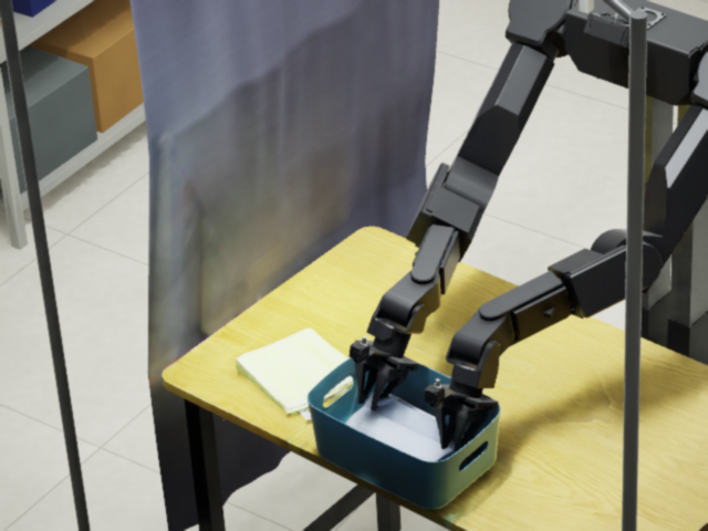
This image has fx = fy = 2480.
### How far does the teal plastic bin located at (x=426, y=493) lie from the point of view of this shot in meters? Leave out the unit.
4.10

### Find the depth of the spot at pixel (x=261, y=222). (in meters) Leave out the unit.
4.55

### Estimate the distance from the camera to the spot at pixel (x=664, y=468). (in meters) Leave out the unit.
4.18

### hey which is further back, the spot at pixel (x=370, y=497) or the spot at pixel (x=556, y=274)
spot at pixel (x=370, y=497)

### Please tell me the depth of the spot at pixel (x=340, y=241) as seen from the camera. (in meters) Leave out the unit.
4.82

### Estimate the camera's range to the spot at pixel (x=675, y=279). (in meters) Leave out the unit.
4.70

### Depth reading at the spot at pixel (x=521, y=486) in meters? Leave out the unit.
4.17

